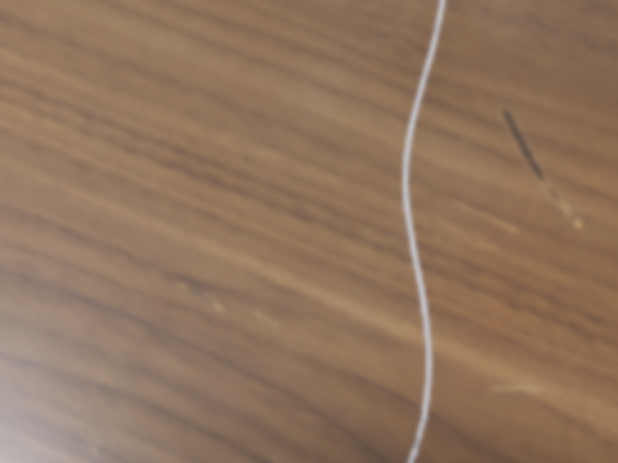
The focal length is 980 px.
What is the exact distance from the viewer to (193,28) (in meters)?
0.286

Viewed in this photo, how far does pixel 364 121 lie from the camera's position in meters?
0.290

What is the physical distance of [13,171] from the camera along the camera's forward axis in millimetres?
264

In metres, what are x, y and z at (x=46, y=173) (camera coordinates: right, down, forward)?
(-0.072, -0.017, 0.266)

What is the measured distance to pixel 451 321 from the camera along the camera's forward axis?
0.280 meters

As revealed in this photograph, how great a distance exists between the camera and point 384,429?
0.881ft

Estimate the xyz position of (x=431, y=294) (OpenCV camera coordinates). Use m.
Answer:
(0.031, 0.018, 0.281)

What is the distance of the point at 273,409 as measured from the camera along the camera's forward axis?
0.864ft

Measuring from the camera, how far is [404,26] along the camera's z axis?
30.0 centimetres

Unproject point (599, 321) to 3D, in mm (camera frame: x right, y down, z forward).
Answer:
(75, 25, 290)

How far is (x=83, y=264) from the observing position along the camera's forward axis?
262mm

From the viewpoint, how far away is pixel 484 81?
30.1cm
